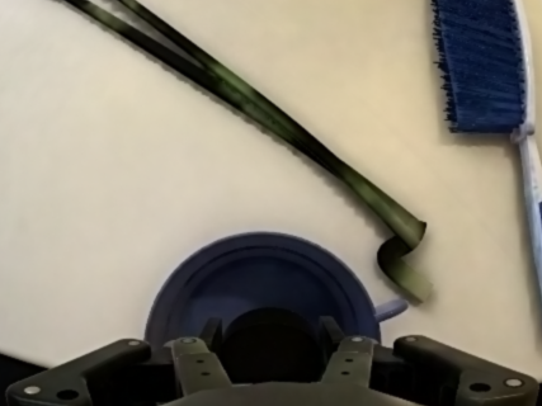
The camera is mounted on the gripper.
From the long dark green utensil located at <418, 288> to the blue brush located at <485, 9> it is 21.1 centimeters.
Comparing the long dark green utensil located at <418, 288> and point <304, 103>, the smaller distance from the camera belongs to the long dark green utensil located at <418, 288>.
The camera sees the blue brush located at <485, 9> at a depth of 23.5 centimeters.
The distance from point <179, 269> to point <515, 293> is 21.1 centimeters.
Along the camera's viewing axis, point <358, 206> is 22.7 centimeters out.
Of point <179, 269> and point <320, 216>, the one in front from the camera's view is point <179, 269>.
